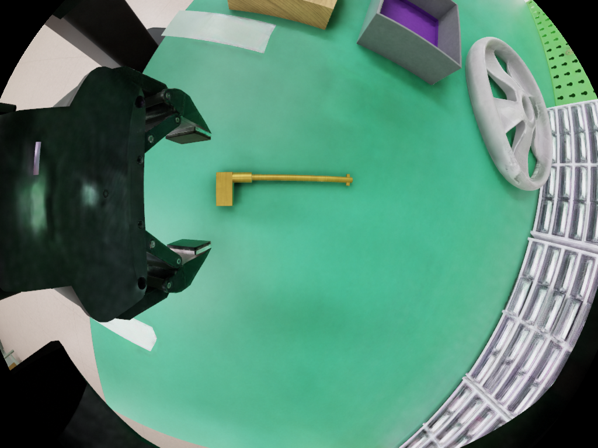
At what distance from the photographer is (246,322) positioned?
0.231 metres

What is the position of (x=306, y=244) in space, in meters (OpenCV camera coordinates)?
(0.008, 0.021, 0.227)

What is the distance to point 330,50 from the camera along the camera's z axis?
0.659 feet

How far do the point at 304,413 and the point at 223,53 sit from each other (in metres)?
0.505

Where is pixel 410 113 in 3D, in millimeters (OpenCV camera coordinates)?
(134, -133, 223)

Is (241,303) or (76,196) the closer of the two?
(76,196)

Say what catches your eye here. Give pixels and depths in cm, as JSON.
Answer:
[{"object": "gray wheel", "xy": [531, 125], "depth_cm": 20.6}, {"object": "container", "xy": [406, 32], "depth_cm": 15.2}, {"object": "yellow l-shaped rod", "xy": [225, 195], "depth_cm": 20.0}]

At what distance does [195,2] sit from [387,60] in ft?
0.870

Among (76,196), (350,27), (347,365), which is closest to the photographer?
(76,196)

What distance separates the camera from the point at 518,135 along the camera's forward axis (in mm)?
229

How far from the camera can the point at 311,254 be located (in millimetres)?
229

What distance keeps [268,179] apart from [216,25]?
0.207 meters

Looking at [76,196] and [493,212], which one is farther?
[493,212]

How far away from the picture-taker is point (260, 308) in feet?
0.756

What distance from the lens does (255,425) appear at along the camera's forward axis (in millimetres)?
259

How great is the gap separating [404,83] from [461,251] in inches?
9.45

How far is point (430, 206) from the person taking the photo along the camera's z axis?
0.241 metres

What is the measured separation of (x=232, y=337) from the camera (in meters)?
0.231
